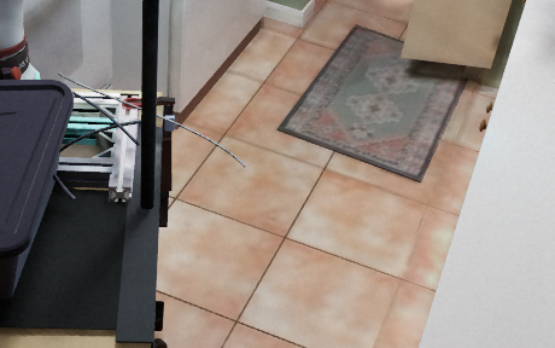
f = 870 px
Input: At what distance from the camera does pixel (72, 46) appear?
a) 4.85 m
b) 2.27 m
c) 1.06 m
d) 0.50 m
Output: b) 2.27 m
Input: Which of these is closer to the viewer: pixel (185, 92) or pixel (35, 301)?
a) pixel (185, 92)
b) pixel (35, 301)
Output: b) pixel (35, 301)
Input: Identify the one closer to the camera: pixel (5, 303) or pixel (179, 75).
a) pixel (5, 303)
b) pixel (179, 75)
Output: a) pixel (5, 303)
